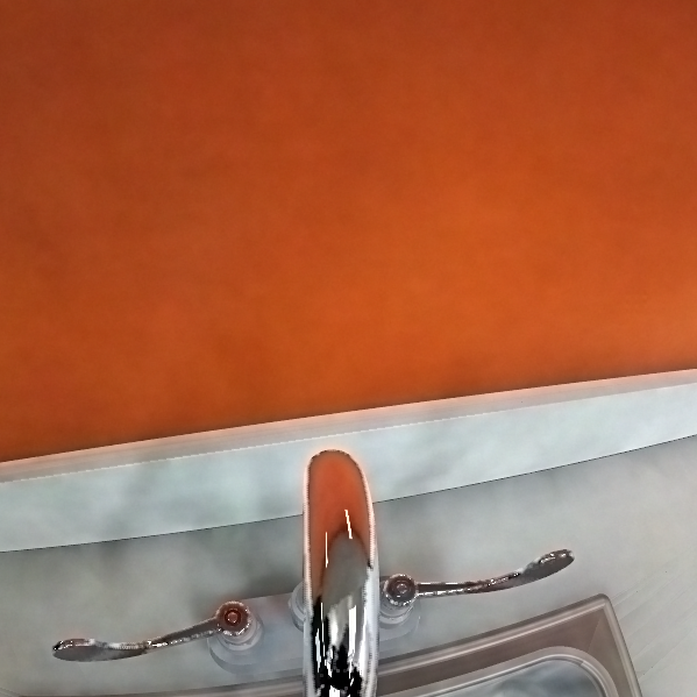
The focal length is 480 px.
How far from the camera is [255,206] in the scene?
197 mm

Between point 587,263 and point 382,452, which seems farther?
point 382,452

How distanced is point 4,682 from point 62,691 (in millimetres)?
53

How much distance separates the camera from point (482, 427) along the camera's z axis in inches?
13.06

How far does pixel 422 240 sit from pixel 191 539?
275 mm

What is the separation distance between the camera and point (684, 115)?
200 millimetres

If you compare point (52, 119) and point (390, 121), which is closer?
point (52, 119)

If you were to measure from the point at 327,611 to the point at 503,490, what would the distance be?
1.108 ft

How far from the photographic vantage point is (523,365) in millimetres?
320

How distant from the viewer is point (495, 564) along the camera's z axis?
0.34m

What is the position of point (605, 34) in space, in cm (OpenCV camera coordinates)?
(11.5, -14.5, 16.6)

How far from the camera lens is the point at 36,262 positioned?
0.594ft

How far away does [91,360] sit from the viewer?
0.745ft

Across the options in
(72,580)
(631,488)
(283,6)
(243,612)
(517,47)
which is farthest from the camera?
(631,488)

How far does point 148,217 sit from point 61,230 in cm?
3.8

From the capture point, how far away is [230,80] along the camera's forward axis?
0.516ft

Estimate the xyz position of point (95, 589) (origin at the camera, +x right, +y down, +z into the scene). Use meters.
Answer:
(-0.191, 0.177, 0.297)
